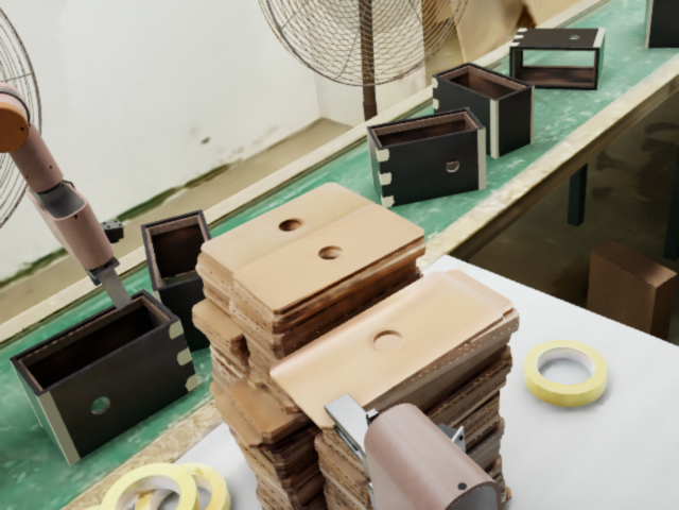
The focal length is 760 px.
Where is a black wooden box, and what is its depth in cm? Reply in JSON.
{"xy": [159, 362], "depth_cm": 108.9}
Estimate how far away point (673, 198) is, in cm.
232.8
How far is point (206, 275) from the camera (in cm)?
84.8
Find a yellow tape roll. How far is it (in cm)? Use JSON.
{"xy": [150, 475], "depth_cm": 94.9}
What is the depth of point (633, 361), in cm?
107.6
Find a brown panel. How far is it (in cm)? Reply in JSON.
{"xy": [312, 380], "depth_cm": 62.8}
